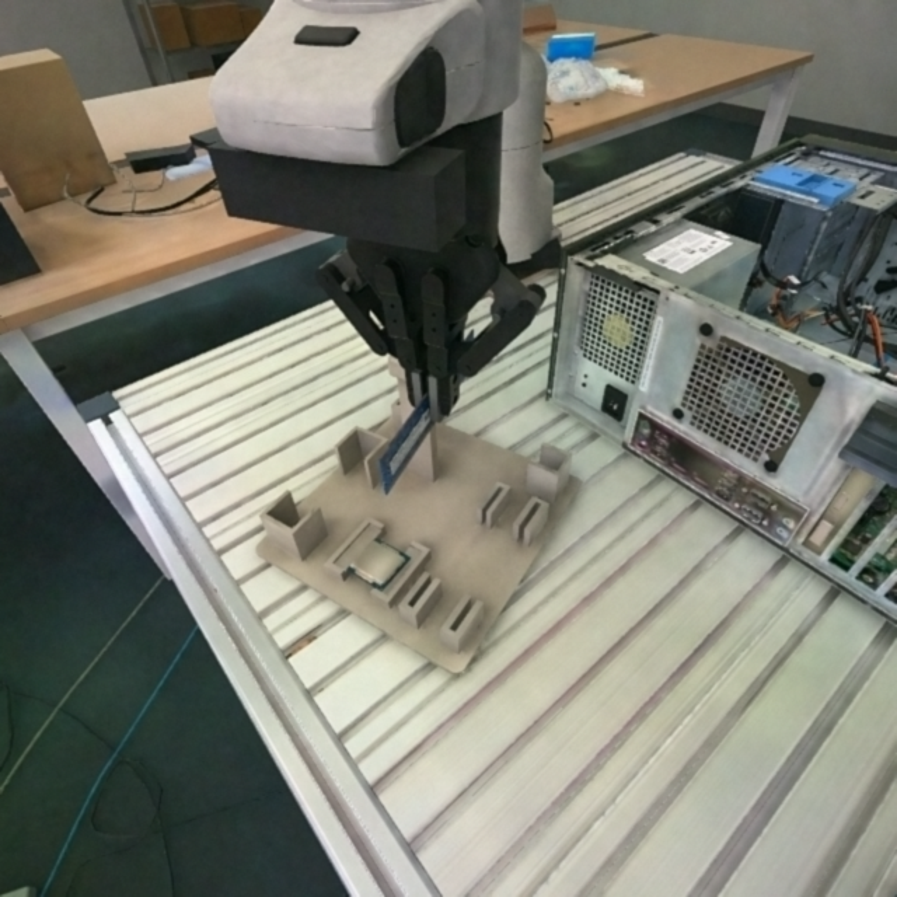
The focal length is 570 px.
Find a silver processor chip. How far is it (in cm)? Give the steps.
Location: (366, 566)
Endpoints: (364, 580), (393, 547)
Apparent span = sqrt((393 - 364)^2 + (580 - 547)^2) = 44 px
Real span ≈ 3.6 cm
Depth = focal length * real span / apparent span = 570 * 3.6 / 44 = 46.6 cm
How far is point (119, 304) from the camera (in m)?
1.005
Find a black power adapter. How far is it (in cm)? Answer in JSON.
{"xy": [163, 161], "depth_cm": 133.0}
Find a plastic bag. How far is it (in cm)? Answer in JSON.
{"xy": [578, 86], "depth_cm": 153.8}
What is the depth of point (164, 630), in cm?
132.0
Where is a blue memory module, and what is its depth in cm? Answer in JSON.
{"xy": [388, 461], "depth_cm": 31.4}
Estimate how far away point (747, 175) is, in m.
0.607
